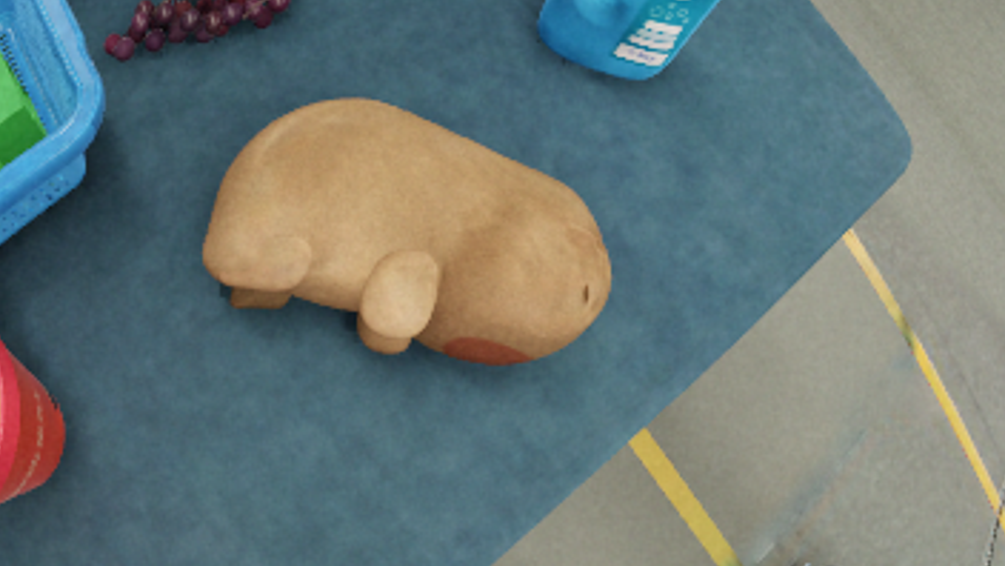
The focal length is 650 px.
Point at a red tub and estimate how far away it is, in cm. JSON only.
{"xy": [47, 444], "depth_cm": 28.7}
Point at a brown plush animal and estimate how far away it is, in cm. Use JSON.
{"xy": [406, 215], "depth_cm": 33.6}
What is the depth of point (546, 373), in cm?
43.7
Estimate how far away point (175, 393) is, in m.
0.357
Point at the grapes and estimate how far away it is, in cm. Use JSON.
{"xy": [209, 21], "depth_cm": 39.1}
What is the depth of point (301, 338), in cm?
39.1
